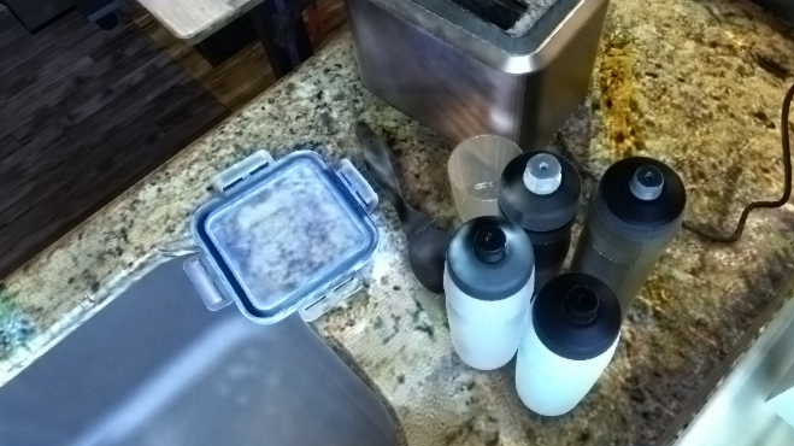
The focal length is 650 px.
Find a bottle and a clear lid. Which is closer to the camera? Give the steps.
Bottle: at (543, 370), depth ≈ 50.8 cm
Clear lid: at (295, 206), depth ≈ 75.7 cm
Depths: 50.8 < 75.7
Closer to the camera: bottle
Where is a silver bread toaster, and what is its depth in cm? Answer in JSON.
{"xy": [539, 72], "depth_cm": 61.4}
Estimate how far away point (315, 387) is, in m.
0.913
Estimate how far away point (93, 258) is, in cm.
73.5
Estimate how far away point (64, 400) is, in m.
0.810
